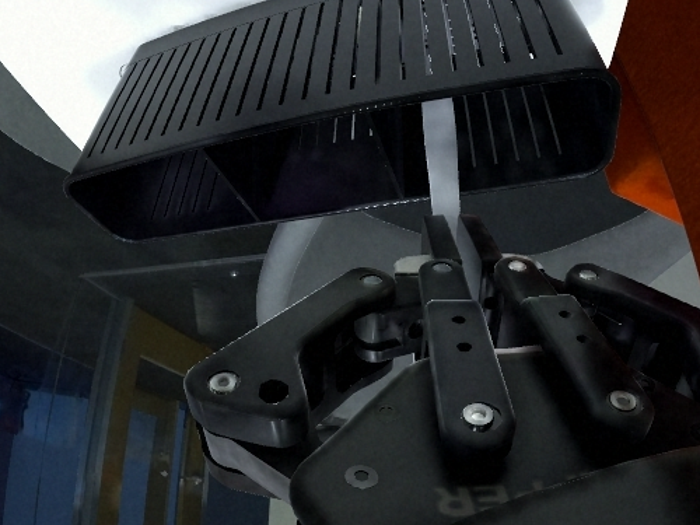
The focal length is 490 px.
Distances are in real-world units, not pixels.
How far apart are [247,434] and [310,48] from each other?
0.569ft

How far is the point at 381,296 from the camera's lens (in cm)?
11.4

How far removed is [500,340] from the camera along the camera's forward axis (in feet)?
0.399

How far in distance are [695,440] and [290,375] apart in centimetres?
7.5

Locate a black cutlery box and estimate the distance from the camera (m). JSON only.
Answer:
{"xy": [237, 88], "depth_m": 0.205}

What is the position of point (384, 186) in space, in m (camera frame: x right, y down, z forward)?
(0.016, -0.035, 0.225)

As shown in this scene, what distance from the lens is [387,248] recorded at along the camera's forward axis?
99.6 centimetres

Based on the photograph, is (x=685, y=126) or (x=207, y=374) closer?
(x=207, y=374)

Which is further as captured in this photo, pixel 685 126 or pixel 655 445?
pixel 685 126

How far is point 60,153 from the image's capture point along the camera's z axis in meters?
0.747

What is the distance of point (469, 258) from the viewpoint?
0.149 metres

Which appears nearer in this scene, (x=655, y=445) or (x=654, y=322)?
(x=655, y=445)

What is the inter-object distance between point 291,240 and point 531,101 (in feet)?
1.681

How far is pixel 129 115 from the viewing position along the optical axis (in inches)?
8.93

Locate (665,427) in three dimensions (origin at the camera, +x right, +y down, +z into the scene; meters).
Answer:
(0.056, 0.031, 0.073)

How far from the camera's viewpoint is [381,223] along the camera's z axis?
3.178ft

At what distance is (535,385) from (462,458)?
0.084 feet

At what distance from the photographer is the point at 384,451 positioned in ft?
0.250
